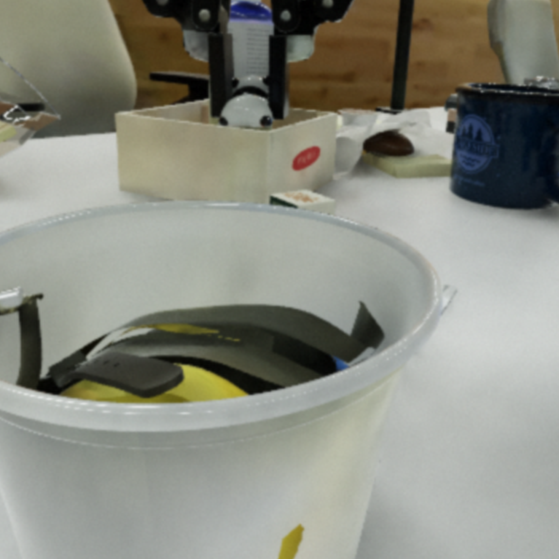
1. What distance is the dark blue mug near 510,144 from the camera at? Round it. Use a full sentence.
The dark blue mug near 510,144 lies at roughly 47 cm from the camera.
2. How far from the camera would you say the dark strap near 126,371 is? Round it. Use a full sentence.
In camera coordinates, the dark strap near 126,371 has a depth of 12 cm.
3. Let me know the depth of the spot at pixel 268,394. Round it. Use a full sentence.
The spot at pixel 268,394 has a depth from the camera of 10 cm.
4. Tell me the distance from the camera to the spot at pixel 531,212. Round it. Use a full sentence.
The spot at pixel 531,212 appears at a camera distance of 49 cm.
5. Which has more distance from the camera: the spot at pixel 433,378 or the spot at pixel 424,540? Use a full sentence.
Between the spot at pixel 424,540 and the spot at pixel 433,378, the one lying at greater depth is the spot at pixel 433,378.
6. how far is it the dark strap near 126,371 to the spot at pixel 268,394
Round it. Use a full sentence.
The dark strap near 126,371 and the spot at pixel 268,394 are 3 cm apart.
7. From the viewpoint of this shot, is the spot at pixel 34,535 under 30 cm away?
Yes.
